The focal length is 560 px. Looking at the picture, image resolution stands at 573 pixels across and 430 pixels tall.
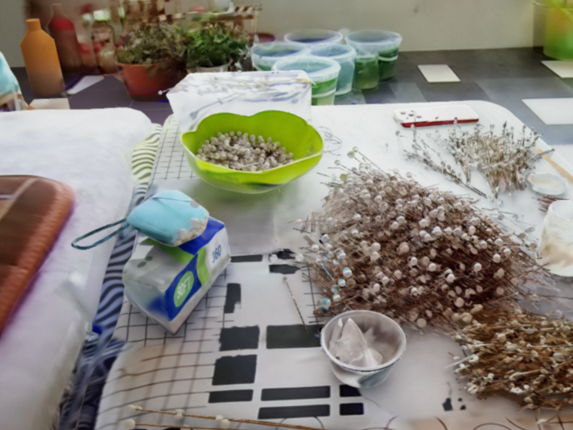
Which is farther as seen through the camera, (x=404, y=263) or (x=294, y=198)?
(x=294, y=198)

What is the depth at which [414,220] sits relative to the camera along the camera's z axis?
2.305 feet

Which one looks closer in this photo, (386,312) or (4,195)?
(386,312)

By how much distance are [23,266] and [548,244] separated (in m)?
0.643

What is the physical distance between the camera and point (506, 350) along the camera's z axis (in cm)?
58.5

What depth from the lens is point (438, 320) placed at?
633mm

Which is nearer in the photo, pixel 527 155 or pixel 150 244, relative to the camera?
pixel 150 244

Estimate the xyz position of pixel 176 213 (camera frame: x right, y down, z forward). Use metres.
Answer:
(-0.126, -0.001, 0.643)

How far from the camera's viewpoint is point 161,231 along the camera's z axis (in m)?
0.625

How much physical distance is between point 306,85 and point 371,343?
64.5 cm

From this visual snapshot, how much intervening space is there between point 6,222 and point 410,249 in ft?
1.757

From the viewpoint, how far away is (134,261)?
24.54 inches

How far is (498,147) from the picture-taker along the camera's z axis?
958 millimetres

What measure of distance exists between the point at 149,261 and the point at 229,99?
0.512 meters

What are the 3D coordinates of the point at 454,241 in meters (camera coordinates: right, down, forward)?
(0.198, 0.032, 0.668)

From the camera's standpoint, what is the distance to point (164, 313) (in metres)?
0.611

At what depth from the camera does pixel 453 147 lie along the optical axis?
1.025 m

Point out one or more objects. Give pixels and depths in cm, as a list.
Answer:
- green bowl [291,124]: 99.5 cm
- light blue pouch [157,223]: 63.2 cm
